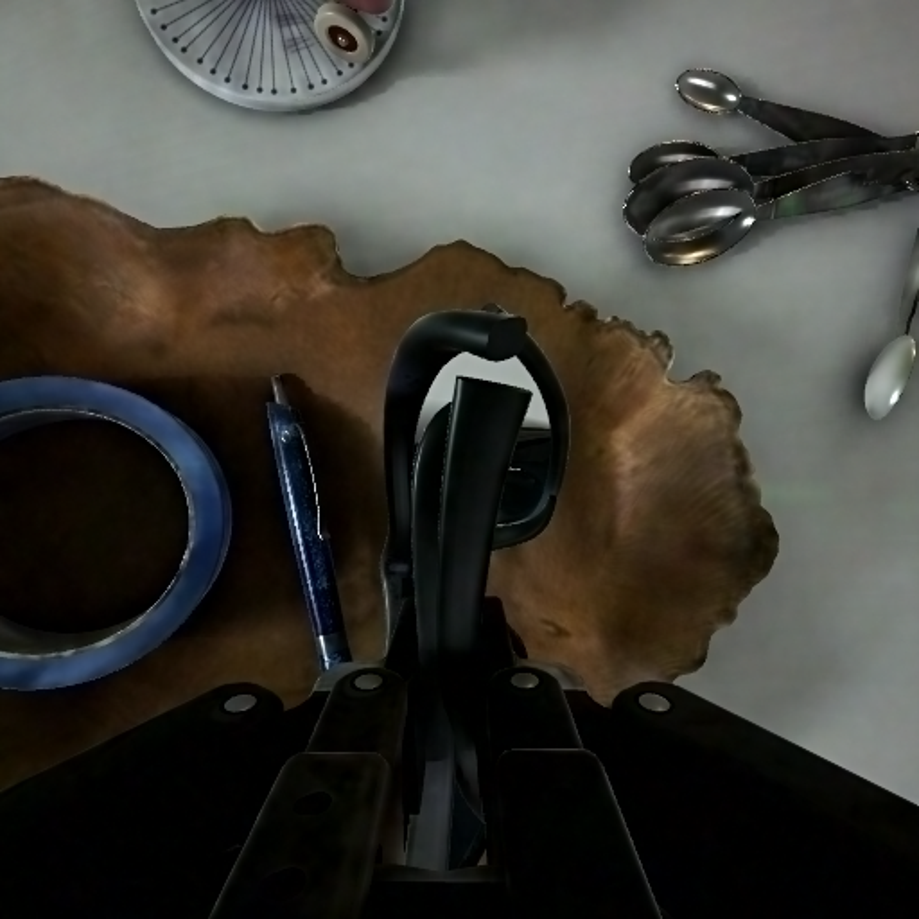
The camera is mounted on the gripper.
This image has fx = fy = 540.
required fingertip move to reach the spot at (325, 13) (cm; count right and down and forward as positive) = (-4.5, -18.9, 8.3)
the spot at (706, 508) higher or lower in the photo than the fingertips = higher
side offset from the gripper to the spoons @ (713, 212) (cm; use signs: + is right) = 10.7
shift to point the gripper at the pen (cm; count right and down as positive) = (-4.8, -1.6)
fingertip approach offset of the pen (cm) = 5.5
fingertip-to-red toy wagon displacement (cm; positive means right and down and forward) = (-4.1, -18.8, 8.3)
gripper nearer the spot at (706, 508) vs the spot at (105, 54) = spot at (706, 508)
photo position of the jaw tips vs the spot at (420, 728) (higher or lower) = higher
